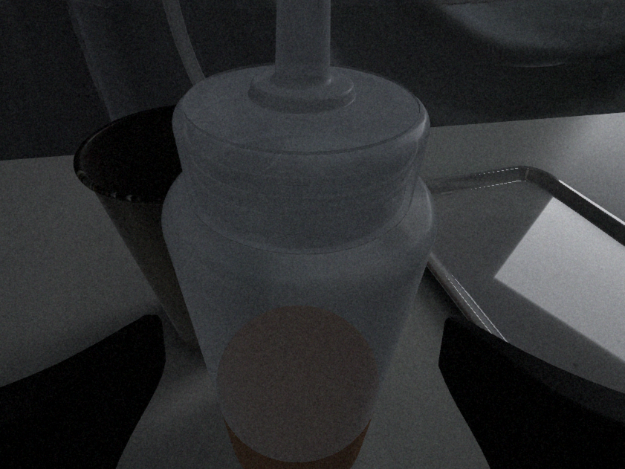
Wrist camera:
Camera distance of the squeeze bottle @ <276, 354>? Roughly is fine.
That's 8 cm.
How distant is the spot at pixel <433, 452> from the spot at pixel <599, 423>? Roughly is fine.
Just about 14 cm.
The spot at pixel <490, 235> or the spot at pixel <609, 119>, which one's closer?
That's the spot at pixel <490, 235>.
Which is the more faraway one, the spot at pixel <450, 367> or the spot at pixel <433, 452>?
The spot at pixel <433, 452> sits farther back.
